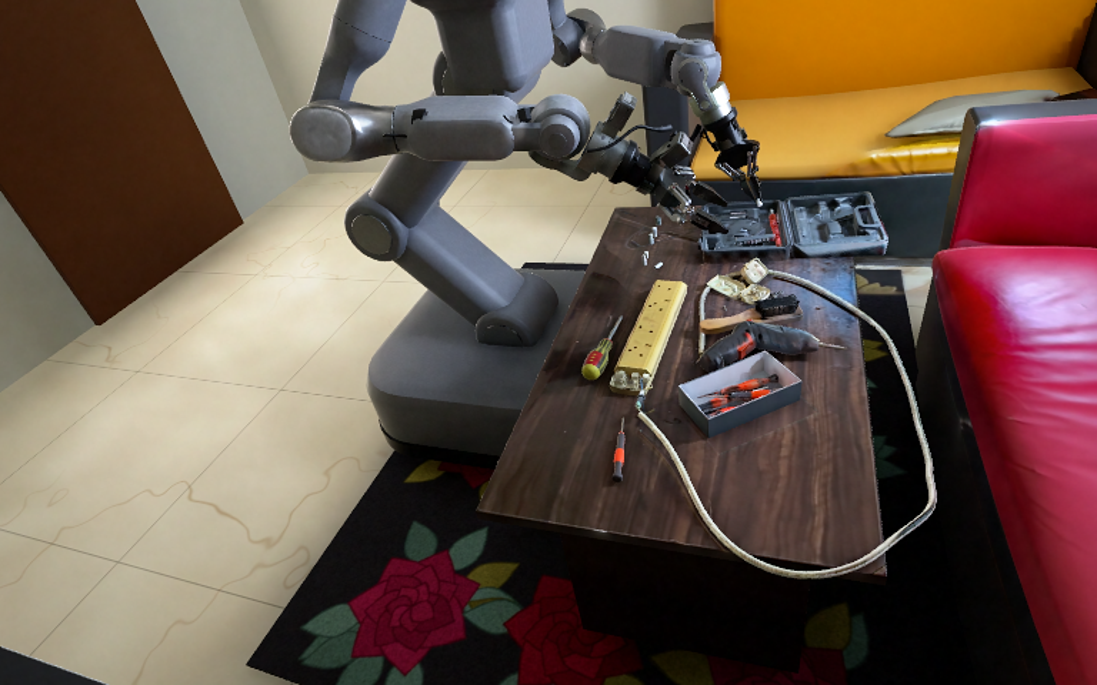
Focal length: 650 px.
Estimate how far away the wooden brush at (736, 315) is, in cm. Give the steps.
Actual size ≈ 16.9 cm
Endpoints: (700, 321), (799, 307)
Size in pixels = √((799 − 700)² + (321 − 307)²) = 100 px
Distance = focal length × actual size / size in pixels = 650 × 16.9 / 100 = 109.8 cm
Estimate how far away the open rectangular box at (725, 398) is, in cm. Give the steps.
Actual size ≈ 16.5 cm
Endpoints: (688, 413), (791, 372)
Size in pixels = √((791 − 688)² + (413 − 372)²) = 111 px
Distance = focal length × actual size / size in pixels = 650 × 16.5 / 111 = 96.6 cm
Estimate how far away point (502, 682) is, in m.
1.176
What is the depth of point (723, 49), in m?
2.304
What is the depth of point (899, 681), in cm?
107.1
